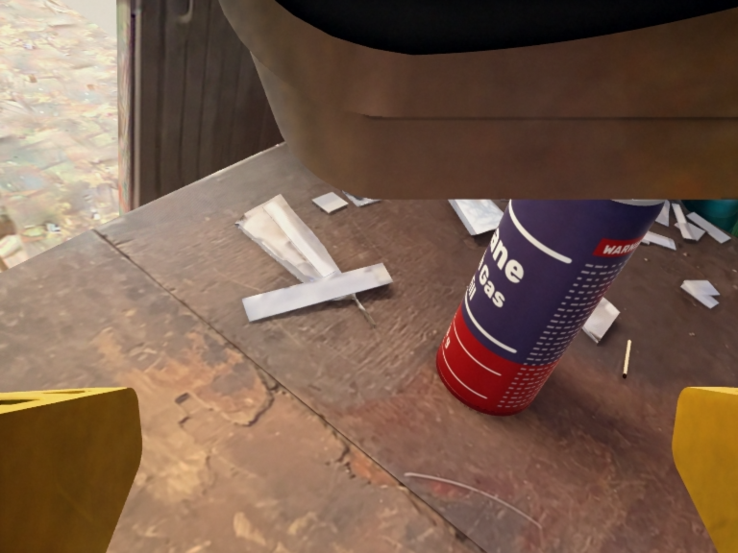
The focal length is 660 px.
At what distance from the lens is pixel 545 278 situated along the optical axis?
312mm

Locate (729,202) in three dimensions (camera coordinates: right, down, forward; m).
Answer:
(0.364, -0.075, 0.664)

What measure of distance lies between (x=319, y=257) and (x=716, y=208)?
18.17 inches

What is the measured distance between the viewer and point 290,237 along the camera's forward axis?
439mm

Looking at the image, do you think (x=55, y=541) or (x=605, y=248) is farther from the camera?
(x=605, y=248)

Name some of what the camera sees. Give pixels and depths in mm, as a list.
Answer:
- loose square scrap (332,204): 488 mm
- loose white strip (274,305): 398 mm

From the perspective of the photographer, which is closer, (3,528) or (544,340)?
(3,528)

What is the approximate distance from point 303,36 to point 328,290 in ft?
1.304

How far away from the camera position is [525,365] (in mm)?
351

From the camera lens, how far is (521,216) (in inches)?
12.23

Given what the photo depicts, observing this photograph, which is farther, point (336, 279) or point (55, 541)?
point (336, 279)

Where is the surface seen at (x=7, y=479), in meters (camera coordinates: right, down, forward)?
(-0.043, 0.024, 0.078)

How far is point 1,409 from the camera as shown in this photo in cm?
8.0

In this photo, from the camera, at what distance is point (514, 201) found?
0.318m

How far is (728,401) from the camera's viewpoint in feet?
0.330

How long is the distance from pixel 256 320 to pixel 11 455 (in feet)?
1.024

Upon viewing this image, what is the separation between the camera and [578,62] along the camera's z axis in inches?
0.69
